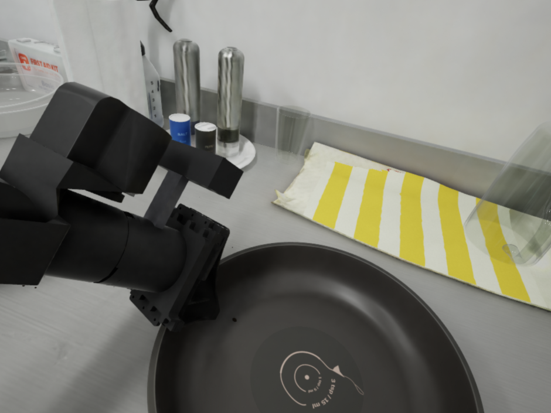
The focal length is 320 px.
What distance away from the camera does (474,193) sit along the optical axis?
689mm

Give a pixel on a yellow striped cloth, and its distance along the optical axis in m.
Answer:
[350,183], 0.686 m

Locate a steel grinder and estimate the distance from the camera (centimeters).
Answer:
[229, 135], 67.9 centimeters

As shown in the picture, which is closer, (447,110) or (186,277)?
(186,277)

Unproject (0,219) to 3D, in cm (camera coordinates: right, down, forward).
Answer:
(-12.2, 0.6, 14.1)

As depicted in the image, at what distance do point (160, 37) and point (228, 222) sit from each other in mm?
508

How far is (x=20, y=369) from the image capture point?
316 mm

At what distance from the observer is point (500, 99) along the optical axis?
601mm

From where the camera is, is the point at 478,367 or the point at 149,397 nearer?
the point at 149,397

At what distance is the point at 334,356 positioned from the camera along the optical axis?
0.366 m

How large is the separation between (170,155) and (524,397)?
0.467 meters

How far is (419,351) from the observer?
36.7 centimetres

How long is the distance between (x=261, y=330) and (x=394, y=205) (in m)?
0.390

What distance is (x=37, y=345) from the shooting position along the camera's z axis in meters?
0.337

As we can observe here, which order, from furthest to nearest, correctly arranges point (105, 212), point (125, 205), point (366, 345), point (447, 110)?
point (447, 110) > point (125, 205) > point (366, 345) > point (105, 212)

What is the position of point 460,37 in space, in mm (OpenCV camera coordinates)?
(328, -300, 571)

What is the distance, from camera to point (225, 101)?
0.636m

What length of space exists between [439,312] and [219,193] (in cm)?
37.3

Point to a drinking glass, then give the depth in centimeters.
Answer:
(286, 125), 66.1 centimeters

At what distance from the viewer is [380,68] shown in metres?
0.637
